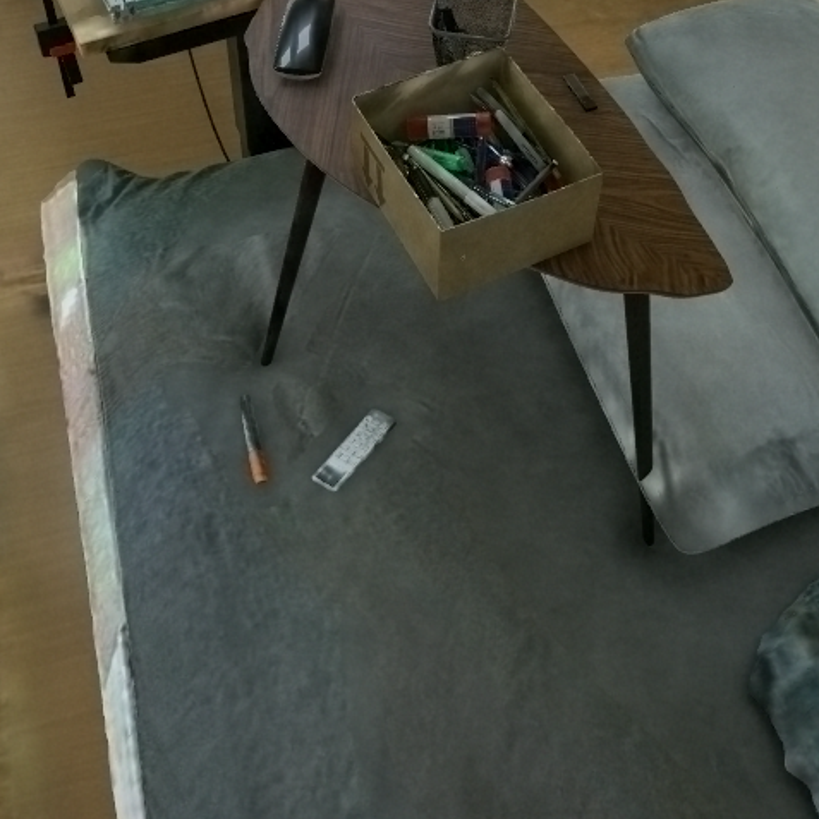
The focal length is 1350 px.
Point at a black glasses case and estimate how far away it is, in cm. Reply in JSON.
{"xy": [297, 31], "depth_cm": 172.3}
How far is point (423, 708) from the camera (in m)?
1.662
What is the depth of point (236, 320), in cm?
205.4
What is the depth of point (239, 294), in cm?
207.3
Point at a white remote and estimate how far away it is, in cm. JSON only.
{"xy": [339, 469], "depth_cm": 187.3}
